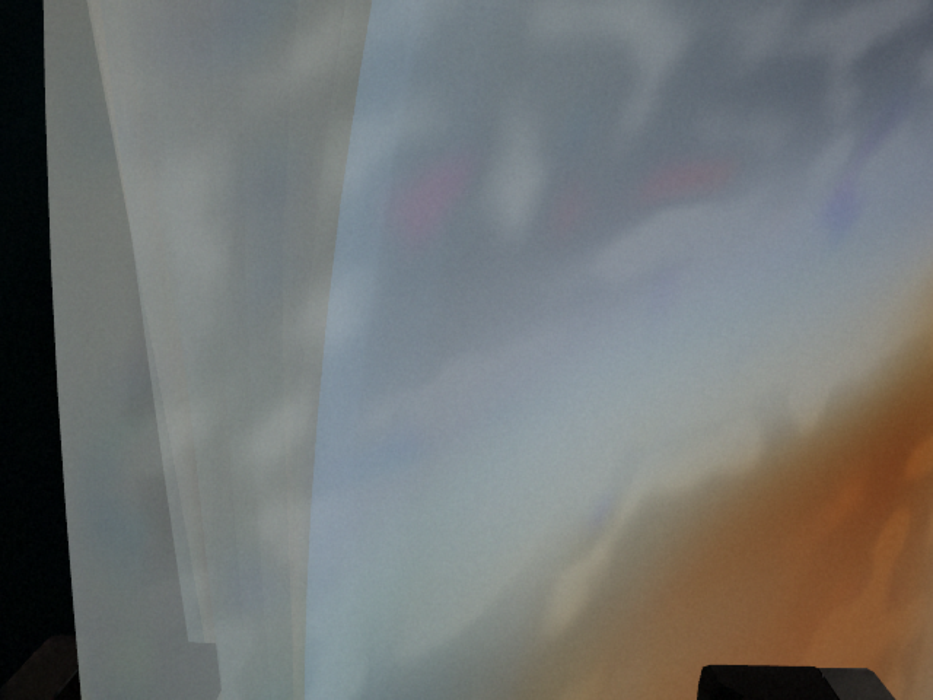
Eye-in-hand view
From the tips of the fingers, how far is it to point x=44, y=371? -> ~53 millimetres
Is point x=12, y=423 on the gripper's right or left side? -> left
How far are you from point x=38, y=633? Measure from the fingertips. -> ~49 millimetres
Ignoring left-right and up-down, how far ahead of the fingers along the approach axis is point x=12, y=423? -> ~10 millimetres
